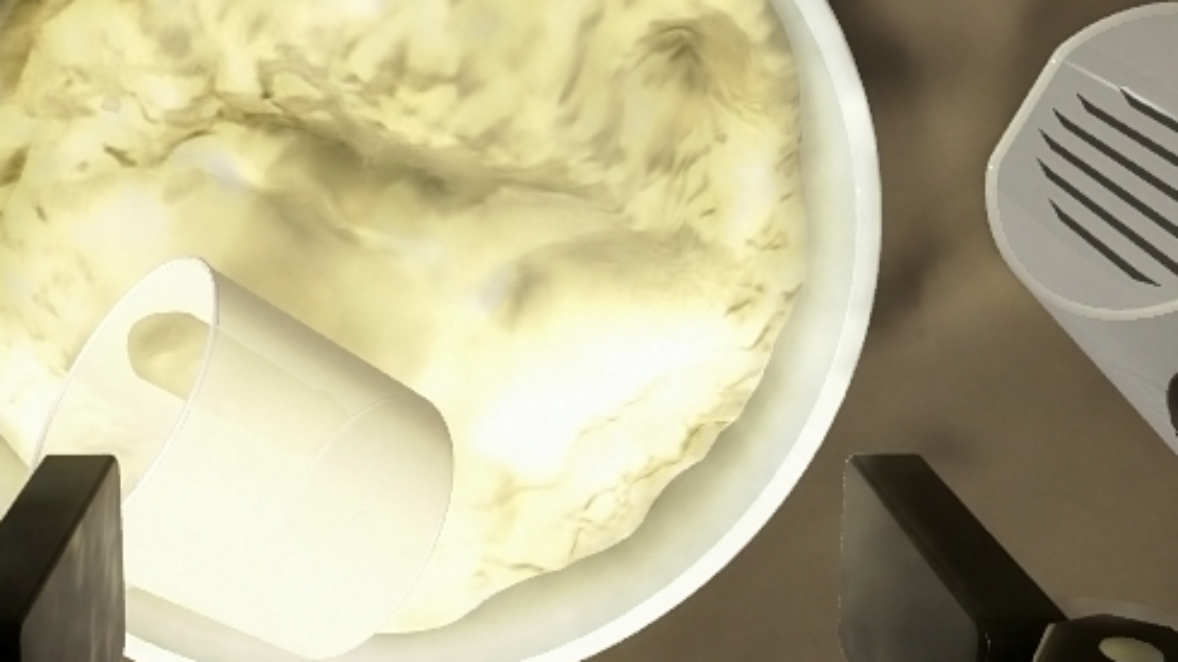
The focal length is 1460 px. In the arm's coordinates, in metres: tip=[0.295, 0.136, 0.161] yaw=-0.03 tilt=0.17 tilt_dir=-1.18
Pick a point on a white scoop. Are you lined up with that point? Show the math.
White scoop: at (307, 513)
Going straight down, the gripper lands at: (418, 179)
Error right in the image ≈ -0.019 m
Error up in the image ≈ -0.028 m
Image right, in the arm's axes = (cos(yaw), sin(yaw)) = (cos(-0.03), sin(-0.03)) = (1.000, -0.030)
Image up, in the arm's axes = (-sin(yaw), cos(yaw)) = (0.030, 1.000)
Move = error right * image right + error up * image up = -0.019 * (1.000, -0.030) + (-0.028) * (0.030, 1.000) = (-0.020, -0.027) m
New position = tip + move = (0.295, 0.136) + (-0.020, -0.027) = (0.275, 0.109) m
Distance to move = sqrt((-0.020)^2 + (-0.027)^2) = 0.034 m
Lined up (within 0.02 m)? 0.034 >= 0.02, so no
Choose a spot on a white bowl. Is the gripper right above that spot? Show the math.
White bowl: at (731, 470)
Going straight down, the gripper lands at: (418, 179)
Error right in the image ≈ 0.055 m
Error up in the image ≈ -0.052 m
Image right, in the arm's axes = (cos(yaw), sin(yaw)) = (cos(-0.03), sin(-0.03)) = (1.000, -0.030)
Image up, in the arm's axes = (-sin(yaw), cos(yaw)) = (0.030, 1.000)
Move = error right * image right + error up * image up = 0.055 * (1.000, -0.030) + (-0.052) * (0.030, 1.000) = (0.053, -0.054) m
New position = tip + move = (0.295, 0.136) + (0.053, -0.054) = (0.348, 0.082) m
Distance to move = sqrt(0.053^2 + (-0.054)^2) = 0.076 m
Lined up (within 0.02 m)? 0.076 >= 0.02, so no
